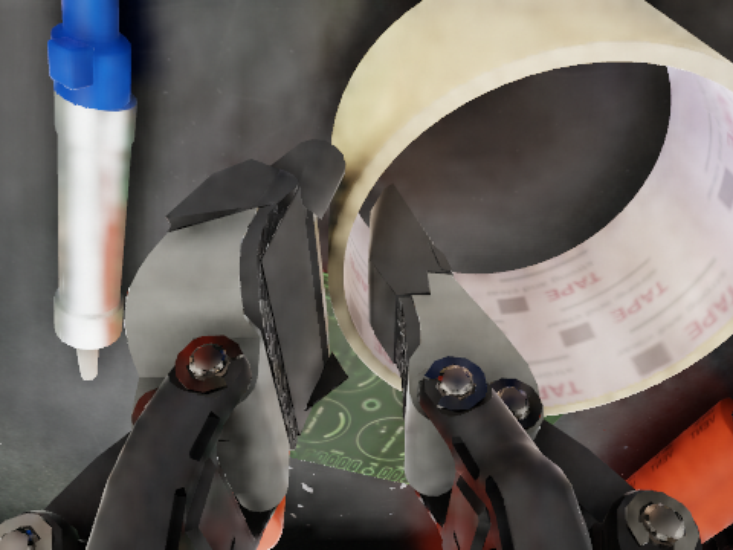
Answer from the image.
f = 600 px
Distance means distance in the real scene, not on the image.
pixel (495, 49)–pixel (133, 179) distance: 0.118 m
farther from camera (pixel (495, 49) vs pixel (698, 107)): pixel (698, 107)
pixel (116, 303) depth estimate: 0.189 m
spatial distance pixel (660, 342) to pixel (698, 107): 0.053 m
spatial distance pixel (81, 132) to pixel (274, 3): 0.056 m
